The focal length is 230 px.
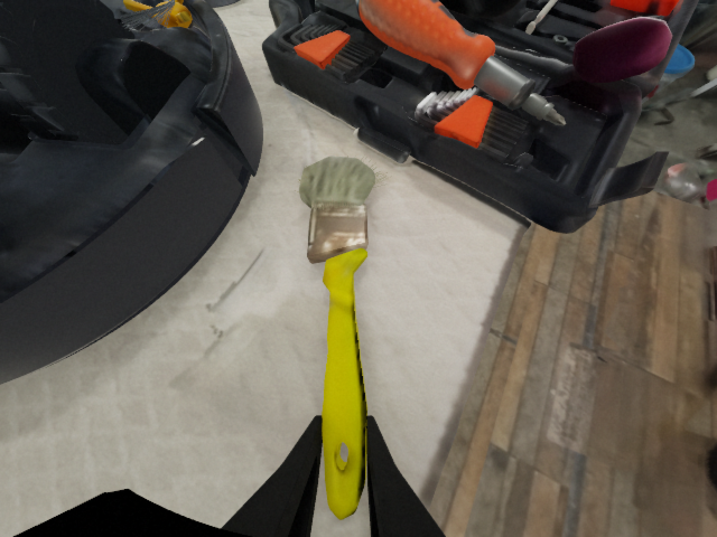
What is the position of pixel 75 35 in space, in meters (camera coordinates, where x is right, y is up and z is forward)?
(-0.128, 0.105, 0.102)

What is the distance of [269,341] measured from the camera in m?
0.133

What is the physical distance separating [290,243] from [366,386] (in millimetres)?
102

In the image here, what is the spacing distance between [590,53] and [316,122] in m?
0.195

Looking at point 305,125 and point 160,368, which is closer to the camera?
point 160,368

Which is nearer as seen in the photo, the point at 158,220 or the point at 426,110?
the point at 158,220

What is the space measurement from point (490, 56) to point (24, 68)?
0.791 ft

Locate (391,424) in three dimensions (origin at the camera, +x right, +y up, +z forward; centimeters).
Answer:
(1.7, -8.1, 11.7)

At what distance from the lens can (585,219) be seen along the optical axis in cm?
13.7

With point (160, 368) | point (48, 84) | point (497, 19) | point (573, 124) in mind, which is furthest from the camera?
point (497, 19)

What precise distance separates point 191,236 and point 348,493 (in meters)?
0.155

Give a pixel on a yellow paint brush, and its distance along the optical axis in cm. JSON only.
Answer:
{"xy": [338, 238], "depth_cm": 14.1}

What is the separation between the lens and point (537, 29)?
0.688ft

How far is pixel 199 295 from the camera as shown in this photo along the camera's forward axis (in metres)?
0.144

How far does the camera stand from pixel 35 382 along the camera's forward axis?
127 mm

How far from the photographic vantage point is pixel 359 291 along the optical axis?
5.67 inches

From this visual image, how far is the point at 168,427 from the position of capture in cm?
11.8

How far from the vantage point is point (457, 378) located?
0.125 metres
